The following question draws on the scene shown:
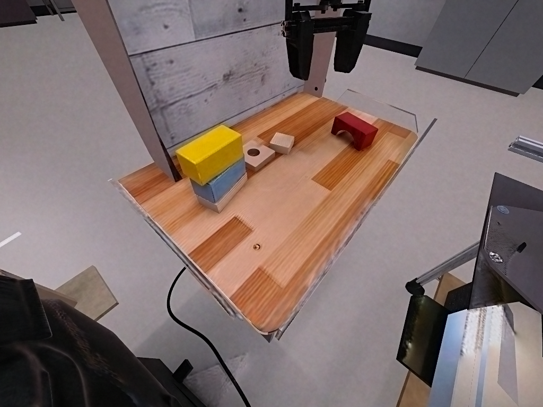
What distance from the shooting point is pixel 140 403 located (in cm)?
24.8

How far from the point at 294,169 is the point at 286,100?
202 mm

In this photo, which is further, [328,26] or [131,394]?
[131,394]

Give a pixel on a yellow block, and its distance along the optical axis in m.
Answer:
(226,144), 0.198 m

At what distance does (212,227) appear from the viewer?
225 mm

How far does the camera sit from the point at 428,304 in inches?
7.20

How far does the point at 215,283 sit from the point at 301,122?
0.299m

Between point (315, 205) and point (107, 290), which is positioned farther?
point (107, 290)

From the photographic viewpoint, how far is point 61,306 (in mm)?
323

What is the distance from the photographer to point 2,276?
0.553 ft

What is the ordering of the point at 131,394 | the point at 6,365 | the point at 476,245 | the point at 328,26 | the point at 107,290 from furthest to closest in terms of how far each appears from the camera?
the point at 107,290 → the point at 476,245 → the point at 131,394 → the point at 328,26 → the point at 6,365

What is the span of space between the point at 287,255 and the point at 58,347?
26.0 cm

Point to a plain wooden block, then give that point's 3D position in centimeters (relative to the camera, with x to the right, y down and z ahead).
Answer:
[235,187], at (-4.2, -1.9, 24.7)

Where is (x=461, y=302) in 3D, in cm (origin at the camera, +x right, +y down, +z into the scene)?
(43.0, 22.5, 47.1)

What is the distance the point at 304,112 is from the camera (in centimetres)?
39.1

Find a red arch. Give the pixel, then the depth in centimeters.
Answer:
(360, 126), 30.9 centimeters

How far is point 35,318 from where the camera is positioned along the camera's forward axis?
152mm

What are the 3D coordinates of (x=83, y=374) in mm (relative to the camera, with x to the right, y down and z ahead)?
(-193, 175, 213)

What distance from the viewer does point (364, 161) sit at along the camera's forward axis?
1.004 ft

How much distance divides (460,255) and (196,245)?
0.633 metres
